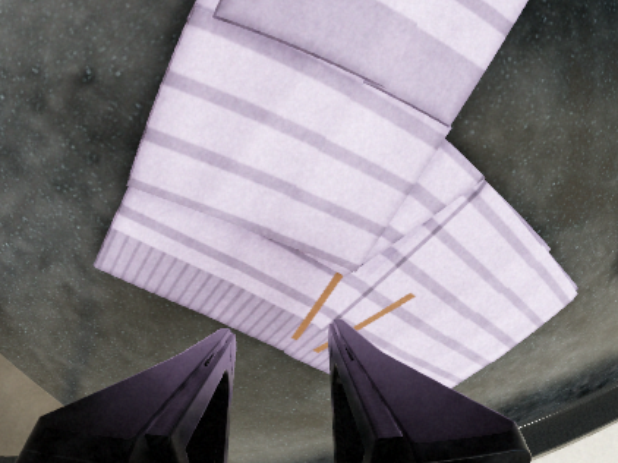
Query: Which is in closer range of the fingertips, the purple striped cloth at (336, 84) or the point at (274, 381)? Answer in JSON.
Result: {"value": "purple striped cloth"}
Query: The point at (192, 286): nearer than 6 centimetres to the end effector's fingertips? Answer in JSON.
Result: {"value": false}
